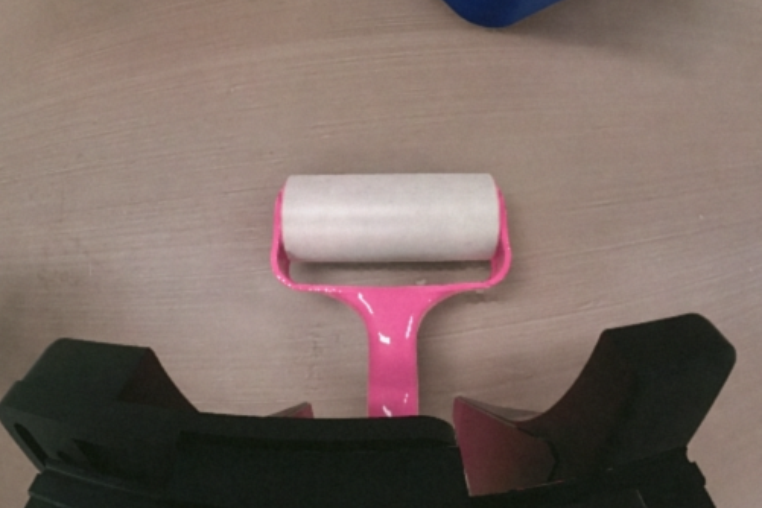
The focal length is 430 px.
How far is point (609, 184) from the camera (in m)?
0.239
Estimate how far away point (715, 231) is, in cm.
22.8
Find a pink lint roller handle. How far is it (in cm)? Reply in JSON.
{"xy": [387, 388], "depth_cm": 16.6}
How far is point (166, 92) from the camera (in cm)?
26.2
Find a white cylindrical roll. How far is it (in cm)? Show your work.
Position in the image: (438, 210)
Edges: (280, 217), (500, 217)
Apparent size = 500 - 280 = 220 px
Actual size ~ 9.9 cm
Depth = focal length * actual size / apparent size = 430 * 9.9 / 220 = 19.4 cm
